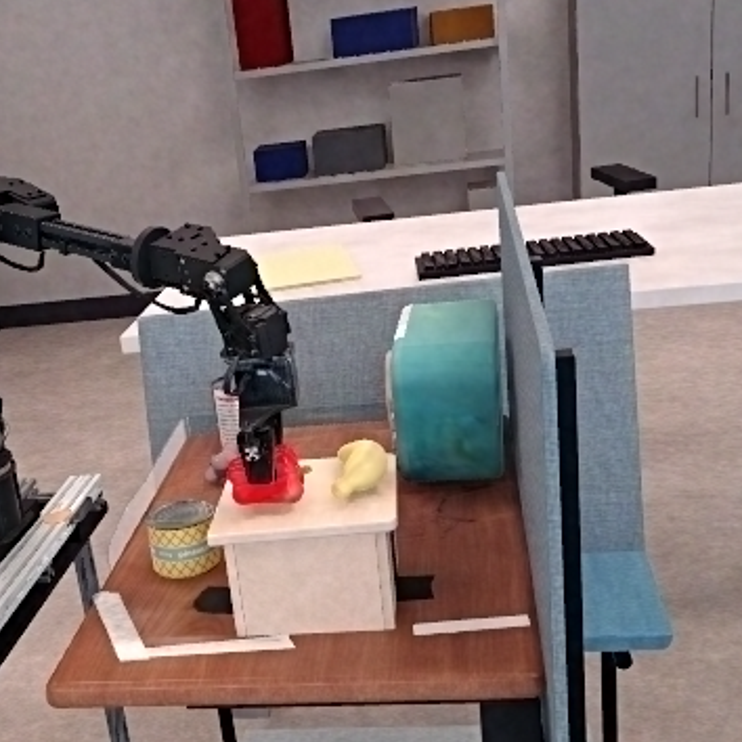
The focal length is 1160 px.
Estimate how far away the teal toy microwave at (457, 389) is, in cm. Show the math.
Real size ≈ 12.4 cm
Opposite edges: (385, 393), (500, 388)
Size in pixels = √((500 - 385)² + (393 - 388)²) = 115 px
Distance = focal length × real size / size in pixels = 1160 × 12.4 / 115 = 125.1 cm
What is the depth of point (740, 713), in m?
1.867
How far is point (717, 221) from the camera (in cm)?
194.3
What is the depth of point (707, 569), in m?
2.317
